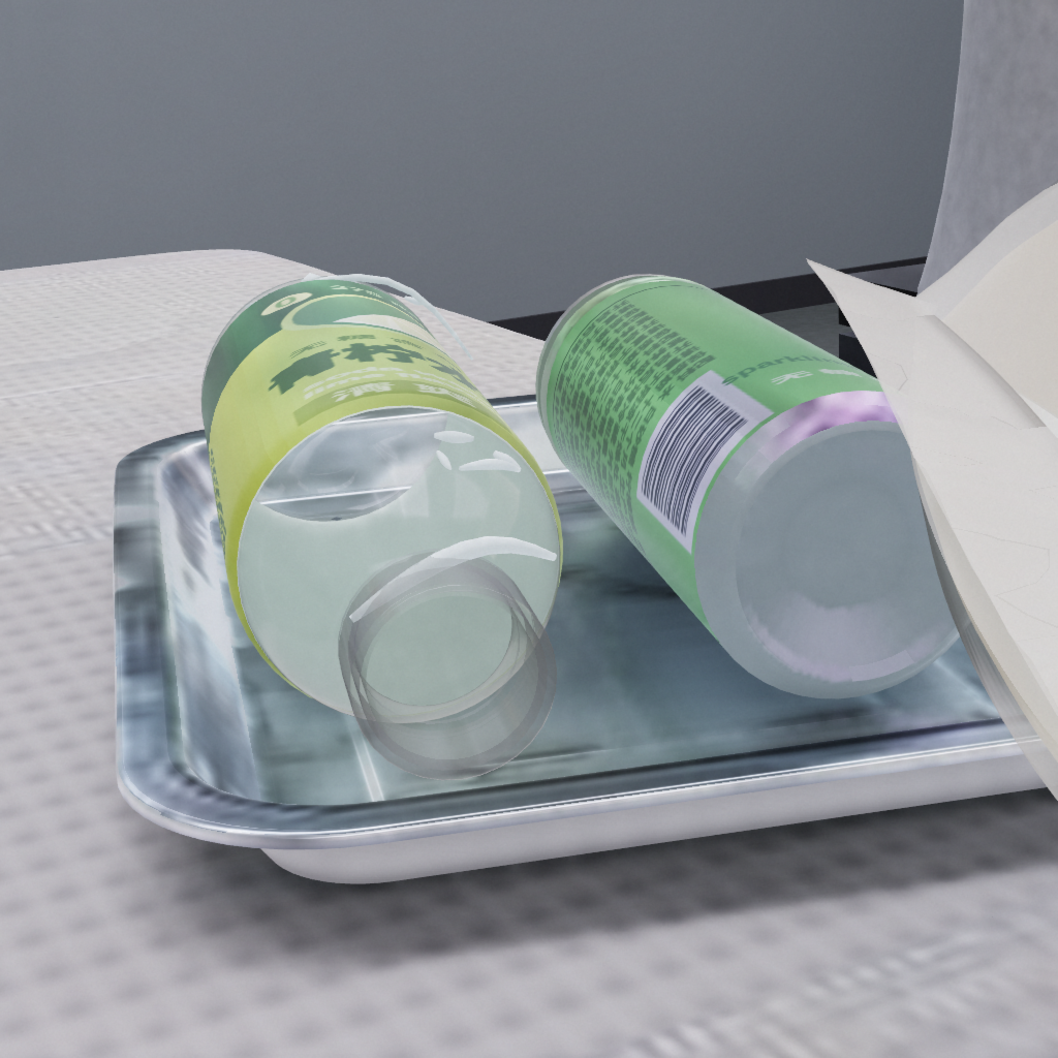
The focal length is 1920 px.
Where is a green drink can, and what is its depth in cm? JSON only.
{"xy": [754, 519], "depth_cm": 32.1}
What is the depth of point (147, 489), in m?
0.439
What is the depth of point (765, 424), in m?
0.320
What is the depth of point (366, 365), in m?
0.348
